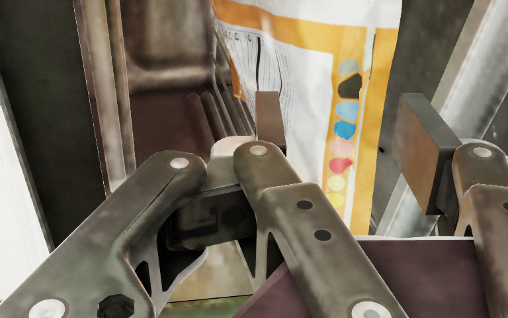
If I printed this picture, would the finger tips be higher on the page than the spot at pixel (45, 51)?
No.

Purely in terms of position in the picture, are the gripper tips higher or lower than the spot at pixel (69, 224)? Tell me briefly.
In the picture, the gripper tips appear higher than the spot at pixel (69, 224).

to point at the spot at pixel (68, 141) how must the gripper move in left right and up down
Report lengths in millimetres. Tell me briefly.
Approximately 93mm to the left and 16mm down.

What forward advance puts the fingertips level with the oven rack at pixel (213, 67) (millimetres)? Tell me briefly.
Roughly 236mm ahead of the tips.

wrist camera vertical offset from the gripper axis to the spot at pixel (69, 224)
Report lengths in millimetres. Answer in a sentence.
It's 61mm down.

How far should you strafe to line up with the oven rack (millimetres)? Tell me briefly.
From here, 52mm to the left.

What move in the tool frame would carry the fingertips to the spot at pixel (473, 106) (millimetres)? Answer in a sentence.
The TCP reaches the spot at pixel (473, 106) after a tool-frame translation of 62mm to the right, 13mm down and 34mm forward.

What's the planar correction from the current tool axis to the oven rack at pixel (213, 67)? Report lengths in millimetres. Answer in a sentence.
Move the gripper 52mm to the left and 70mm down.

